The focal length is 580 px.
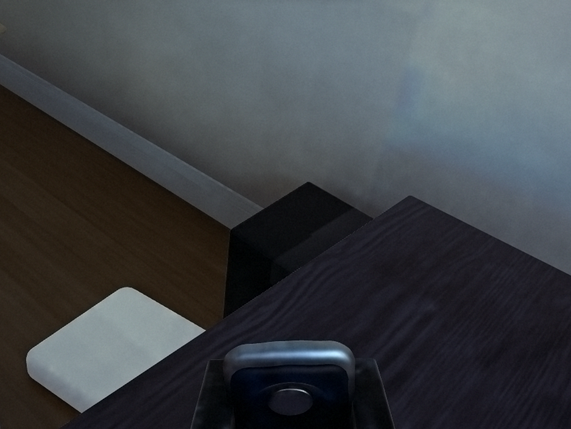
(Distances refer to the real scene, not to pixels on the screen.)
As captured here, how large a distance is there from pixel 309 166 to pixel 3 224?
33.84 inches

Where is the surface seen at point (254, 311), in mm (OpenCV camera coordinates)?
(-19, 60, 356)

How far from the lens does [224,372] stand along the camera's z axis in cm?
10.7

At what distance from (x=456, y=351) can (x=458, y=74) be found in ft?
3.030

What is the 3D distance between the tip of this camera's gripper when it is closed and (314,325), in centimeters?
22.1

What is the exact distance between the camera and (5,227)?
1591 mm

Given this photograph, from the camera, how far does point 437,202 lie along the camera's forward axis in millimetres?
1297

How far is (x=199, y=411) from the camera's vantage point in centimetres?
11.1

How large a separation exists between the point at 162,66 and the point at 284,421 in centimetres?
171.1

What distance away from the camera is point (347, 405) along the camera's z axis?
11.3 centimetres

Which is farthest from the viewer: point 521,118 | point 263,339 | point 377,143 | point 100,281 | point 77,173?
point 77,173

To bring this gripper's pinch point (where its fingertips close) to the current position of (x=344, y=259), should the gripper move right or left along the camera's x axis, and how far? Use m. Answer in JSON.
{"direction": "right", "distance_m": 0.041}

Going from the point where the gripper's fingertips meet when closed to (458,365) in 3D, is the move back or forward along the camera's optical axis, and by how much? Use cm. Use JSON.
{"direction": "forward", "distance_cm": 21.0}

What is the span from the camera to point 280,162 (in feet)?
5.100

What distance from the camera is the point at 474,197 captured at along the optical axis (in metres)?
1.237

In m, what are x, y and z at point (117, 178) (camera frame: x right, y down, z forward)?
(-0.547, -0.117, 1.892)

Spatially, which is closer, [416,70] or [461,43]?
[461,43]

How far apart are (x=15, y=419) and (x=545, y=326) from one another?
3.448ft

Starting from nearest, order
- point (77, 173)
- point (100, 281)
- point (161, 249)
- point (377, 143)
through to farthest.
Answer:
1. point (377, 143)
2. point (100, 281)
3. point (161, 249)
4. point (77, 173)

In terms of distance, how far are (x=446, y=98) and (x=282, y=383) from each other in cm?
117.6

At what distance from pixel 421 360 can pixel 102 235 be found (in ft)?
4.648

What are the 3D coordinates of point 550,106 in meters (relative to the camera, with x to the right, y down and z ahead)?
(0.496, -0.202, 1.078)

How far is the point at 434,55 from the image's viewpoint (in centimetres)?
118.4

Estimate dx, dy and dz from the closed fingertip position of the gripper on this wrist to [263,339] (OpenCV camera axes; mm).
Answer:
(-15, 30, 203)

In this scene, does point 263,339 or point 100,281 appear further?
point 100,281

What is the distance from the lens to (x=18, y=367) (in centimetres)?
121.4

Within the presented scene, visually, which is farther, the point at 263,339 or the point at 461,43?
the point at 461,43
